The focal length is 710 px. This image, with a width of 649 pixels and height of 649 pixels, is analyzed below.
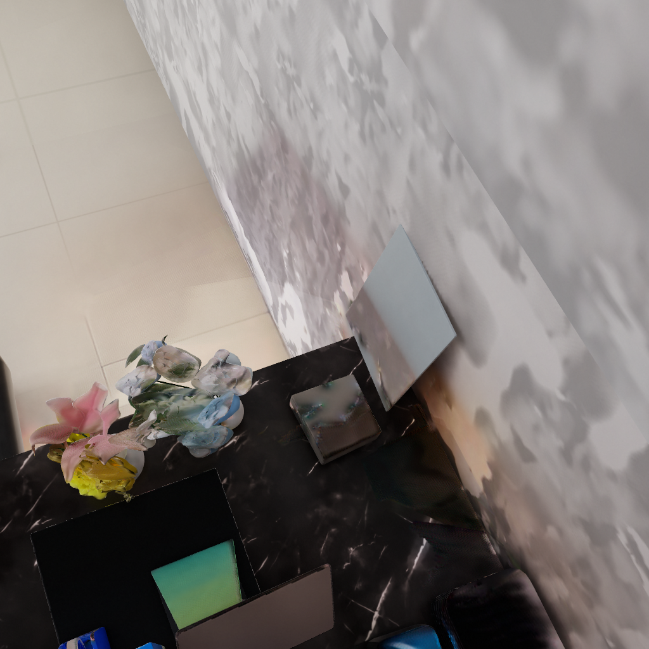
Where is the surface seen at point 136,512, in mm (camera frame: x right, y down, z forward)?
(-323, 323, 1227)

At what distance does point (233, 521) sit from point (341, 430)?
27.7 centimetres

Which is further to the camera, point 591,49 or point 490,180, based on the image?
point 490,180

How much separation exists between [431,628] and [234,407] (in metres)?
0.508

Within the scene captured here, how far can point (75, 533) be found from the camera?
3.940ft

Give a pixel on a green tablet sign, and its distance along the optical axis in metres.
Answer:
(217, 596), 1.073 metres

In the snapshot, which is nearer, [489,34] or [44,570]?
[489,34]

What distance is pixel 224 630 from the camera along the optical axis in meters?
1.033

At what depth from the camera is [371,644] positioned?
4.065 feet

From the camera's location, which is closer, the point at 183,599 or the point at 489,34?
the point at 489,34

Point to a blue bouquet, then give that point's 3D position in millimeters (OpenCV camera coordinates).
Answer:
(203, 433), at (-203, 182, 1196)

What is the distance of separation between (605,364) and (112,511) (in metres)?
0.834

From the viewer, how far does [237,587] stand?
42.69 inches

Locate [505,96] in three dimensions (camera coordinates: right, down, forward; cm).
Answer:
(22.2, -28.0, 87.5)

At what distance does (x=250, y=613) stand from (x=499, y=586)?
45.6 centimetres

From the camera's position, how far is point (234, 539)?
48.33 inches

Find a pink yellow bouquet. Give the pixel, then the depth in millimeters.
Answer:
(81, 459), 1147 millimeters

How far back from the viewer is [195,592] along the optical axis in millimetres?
1089

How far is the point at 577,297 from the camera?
879 millimetres

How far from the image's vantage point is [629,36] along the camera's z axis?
0.673 metres
